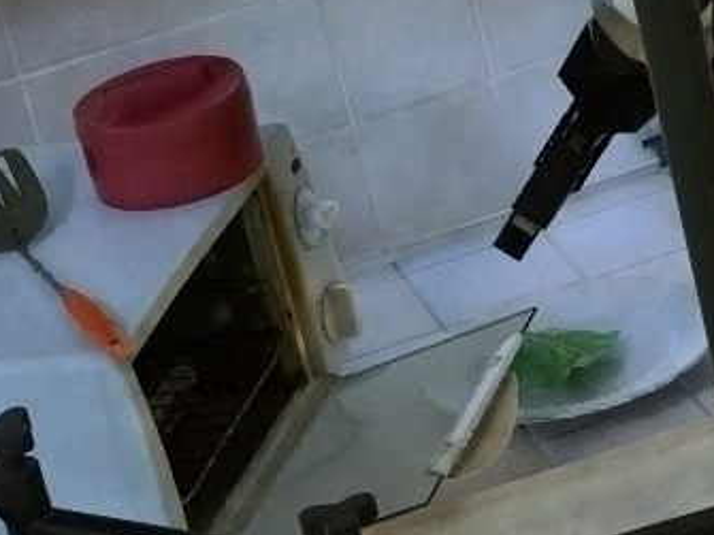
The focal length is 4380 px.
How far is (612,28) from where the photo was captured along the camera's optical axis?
278.0 cm

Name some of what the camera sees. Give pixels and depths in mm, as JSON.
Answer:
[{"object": "orange handled slotted spatula", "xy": [20, 227], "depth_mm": 2914}, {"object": "red container", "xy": [145, 148], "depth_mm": 2891}]

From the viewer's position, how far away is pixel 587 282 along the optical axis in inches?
121.48

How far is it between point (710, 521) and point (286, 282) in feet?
3.191

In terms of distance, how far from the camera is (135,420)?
2719mm

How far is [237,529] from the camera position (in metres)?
2.832

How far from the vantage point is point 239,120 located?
114.83 inches

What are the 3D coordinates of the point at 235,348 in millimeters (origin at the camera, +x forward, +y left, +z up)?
(3029, 84, -56)

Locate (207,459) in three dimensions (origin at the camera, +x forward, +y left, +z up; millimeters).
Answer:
(2863, 97, -125)

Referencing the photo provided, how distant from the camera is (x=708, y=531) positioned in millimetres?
2054

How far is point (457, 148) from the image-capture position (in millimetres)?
3250

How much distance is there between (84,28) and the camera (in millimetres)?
3144
